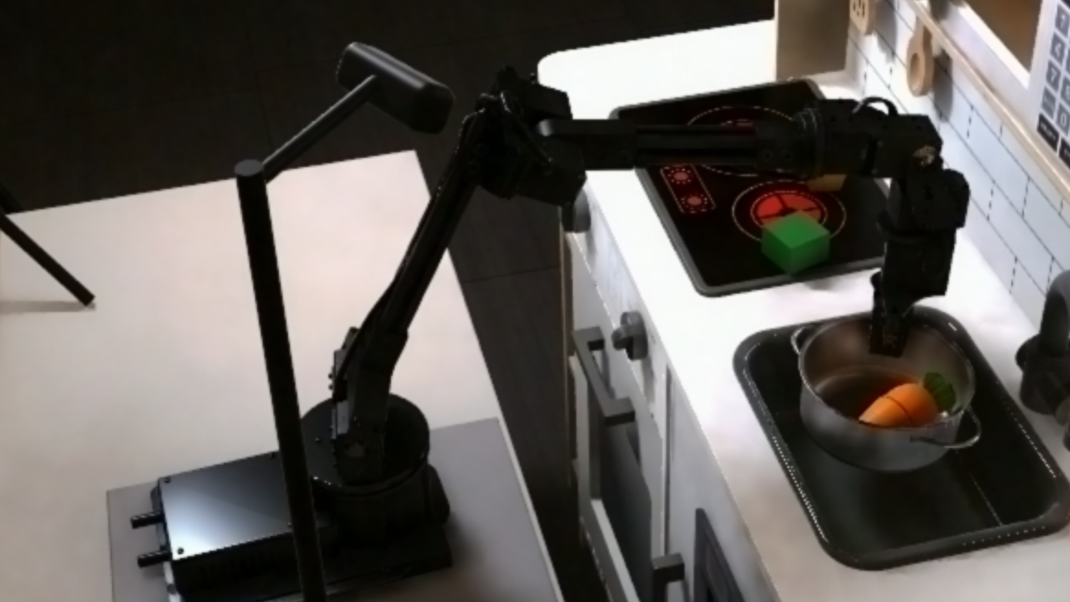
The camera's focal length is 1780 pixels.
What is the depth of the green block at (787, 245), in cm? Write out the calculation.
Physical size ≈ 5.3 cm
Endpoints: (764, 255), (826, 229)
Size in pixels = sqrt((826 - 764)^2 + (255 - 229)^2) = 67 px
Depth = focal length * physical size / size in pixels = 1780 * 5.3 / 67 = 140.8 cm
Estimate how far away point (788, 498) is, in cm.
119.3
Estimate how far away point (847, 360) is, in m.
1.299
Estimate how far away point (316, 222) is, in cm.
167.1
